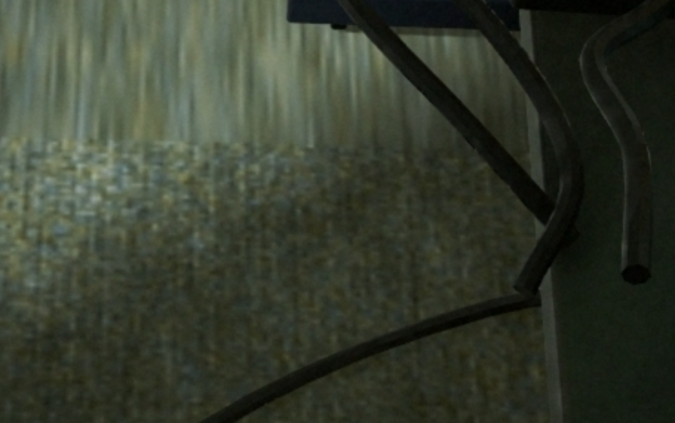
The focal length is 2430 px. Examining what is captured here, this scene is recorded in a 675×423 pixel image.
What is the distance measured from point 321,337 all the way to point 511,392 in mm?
121

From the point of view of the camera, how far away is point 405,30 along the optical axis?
5.456 feet

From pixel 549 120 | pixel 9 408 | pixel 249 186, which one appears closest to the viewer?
pixel 549 120

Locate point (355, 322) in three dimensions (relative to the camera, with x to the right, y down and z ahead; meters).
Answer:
(0.011, 0.069, 1.507)

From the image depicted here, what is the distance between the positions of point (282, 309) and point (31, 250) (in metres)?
0.16

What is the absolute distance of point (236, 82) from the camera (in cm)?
162.2

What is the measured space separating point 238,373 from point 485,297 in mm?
167

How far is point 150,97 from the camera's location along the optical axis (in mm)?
1608

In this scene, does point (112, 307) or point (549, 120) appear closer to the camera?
point (549, 120)

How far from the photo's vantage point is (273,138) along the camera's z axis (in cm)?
159.4

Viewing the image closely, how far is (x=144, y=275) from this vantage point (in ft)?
4.98

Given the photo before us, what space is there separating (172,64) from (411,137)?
168mm

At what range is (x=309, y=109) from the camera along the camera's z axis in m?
1.61

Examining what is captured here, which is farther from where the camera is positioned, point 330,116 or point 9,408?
point 330,116

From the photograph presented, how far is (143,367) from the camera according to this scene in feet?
4.84

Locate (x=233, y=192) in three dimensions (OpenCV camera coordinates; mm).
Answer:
(-67, -12, 1564)

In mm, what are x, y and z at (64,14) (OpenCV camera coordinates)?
(-184, -133, 1648)

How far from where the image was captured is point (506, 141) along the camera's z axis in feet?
5.28

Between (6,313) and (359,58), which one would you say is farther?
(359,58)

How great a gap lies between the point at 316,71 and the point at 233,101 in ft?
0.20

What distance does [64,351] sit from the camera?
1.48 metres

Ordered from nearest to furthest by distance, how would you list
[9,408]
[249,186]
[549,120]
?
[549,120] < [9,408] < [249,186]

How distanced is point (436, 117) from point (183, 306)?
230mm
